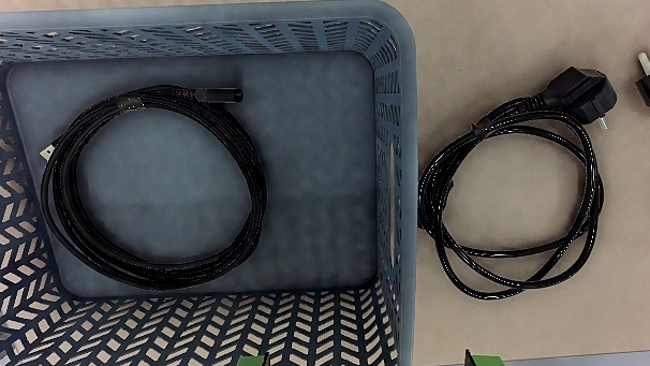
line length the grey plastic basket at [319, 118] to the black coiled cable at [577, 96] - 19.2cm.
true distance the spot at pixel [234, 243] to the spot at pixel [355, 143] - 13.0cm.
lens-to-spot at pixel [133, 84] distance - 31.9cm.
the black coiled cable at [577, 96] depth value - 27.3cm.
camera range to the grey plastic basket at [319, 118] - 31.5cm.
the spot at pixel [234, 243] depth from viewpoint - 33.0cm.
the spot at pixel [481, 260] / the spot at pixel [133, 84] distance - 32.4cm.
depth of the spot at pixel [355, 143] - 31.8cm.
